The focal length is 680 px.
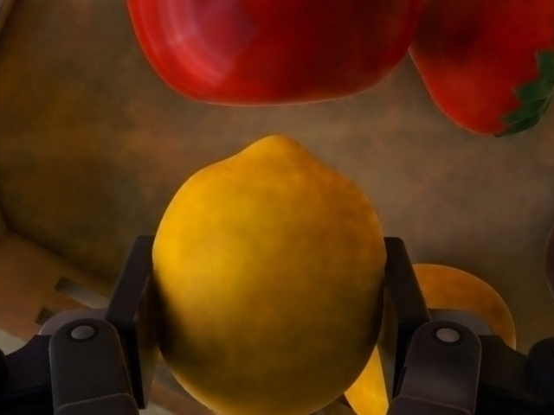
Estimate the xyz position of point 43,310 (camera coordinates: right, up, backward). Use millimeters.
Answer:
(-76, -34, -221)

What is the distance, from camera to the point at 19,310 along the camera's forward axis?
0.212 metres

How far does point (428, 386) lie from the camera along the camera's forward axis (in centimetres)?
10.7

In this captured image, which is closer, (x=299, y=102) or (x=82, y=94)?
(x=299, y=102)

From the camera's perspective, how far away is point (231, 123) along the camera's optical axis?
226 mm

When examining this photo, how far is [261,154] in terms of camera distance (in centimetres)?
14.3

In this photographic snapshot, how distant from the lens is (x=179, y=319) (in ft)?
0.443

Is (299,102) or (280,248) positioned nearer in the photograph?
(280,248)

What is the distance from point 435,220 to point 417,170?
0.068 ft

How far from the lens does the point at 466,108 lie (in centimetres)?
18.7

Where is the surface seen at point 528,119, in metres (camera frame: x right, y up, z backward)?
(0.071, 0.025, -0.190)

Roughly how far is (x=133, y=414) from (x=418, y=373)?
0.149ft

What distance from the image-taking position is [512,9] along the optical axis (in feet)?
0.576

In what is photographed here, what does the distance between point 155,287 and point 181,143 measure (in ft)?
0.311

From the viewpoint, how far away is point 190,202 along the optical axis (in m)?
0.139

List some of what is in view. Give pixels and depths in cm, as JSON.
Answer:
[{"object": "yellow lemon", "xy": [280, 330], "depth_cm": 12.8}]

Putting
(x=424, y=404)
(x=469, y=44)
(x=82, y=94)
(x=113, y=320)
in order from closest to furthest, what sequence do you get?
(x=424, y=404), (x=113, y=320), (x=469, y=44), (x=82, y=94)

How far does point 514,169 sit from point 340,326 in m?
0.126
